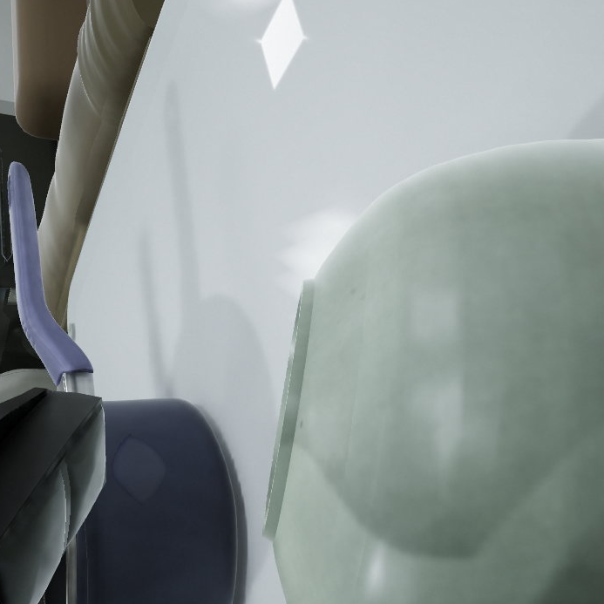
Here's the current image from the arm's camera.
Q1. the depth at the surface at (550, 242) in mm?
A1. 89 millimeters

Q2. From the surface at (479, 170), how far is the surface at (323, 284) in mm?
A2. 33 millimeters

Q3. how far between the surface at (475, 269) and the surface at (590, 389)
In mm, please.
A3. 22 millimeters

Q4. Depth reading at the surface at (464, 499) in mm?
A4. 79 millimeters

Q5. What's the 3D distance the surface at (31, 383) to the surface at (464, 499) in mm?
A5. 1262 millimeters

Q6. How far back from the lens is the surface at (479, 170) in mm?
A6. 108 millimeters

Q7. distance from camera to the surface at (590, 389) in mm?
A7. 77 millimeters

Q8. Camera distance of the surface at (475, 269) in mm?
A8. 90 millimeters

